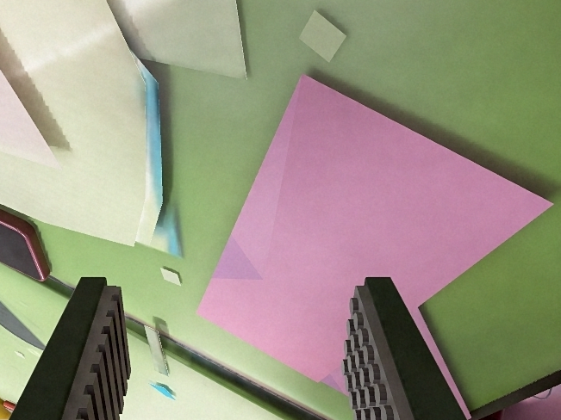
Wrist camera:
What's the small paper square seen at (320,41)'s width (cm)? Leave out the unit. 1.2
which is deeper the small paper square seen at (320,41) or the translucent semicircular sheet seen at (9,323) translucent semicircular sheet
